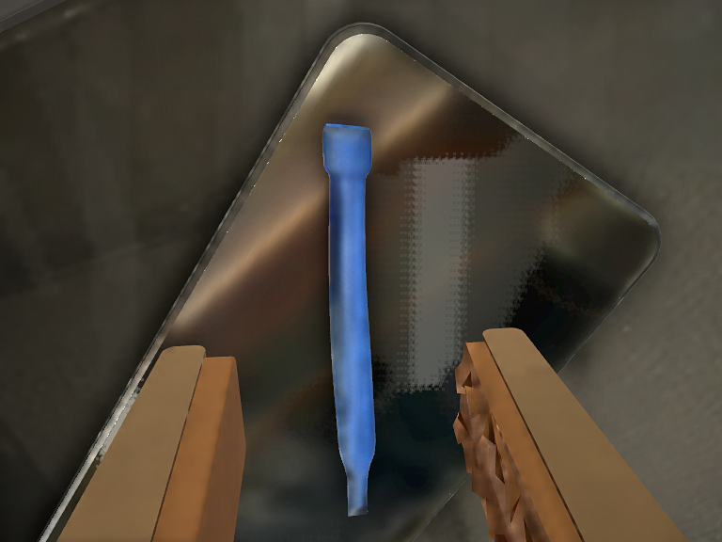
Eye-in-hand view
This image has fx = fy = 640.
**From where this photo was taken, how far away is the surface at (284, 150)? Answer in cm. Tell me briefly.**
The depth of the surface at (284, 150) is 11.1 cm.

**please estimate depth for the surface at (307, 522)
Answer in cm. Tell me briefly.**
Measured from the camera, the surface at (307, 522) is 14.6 cm away.

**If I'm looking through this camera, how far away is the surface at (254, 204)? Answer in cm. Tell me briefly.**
The range from the camera to the surface at (254, 204) is 11.4 cm.

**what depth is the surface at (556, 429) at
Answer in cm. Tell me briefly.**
The surface at (556, 429) is at a depth of 5.2 cm.

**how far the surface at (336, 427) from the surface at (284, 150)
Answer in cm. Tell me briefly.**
The straight-line distance between the surface at (336, 427) and the surface at (284, 150) is 6.0 cm.

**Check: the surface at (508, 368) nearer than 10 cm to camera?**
yes

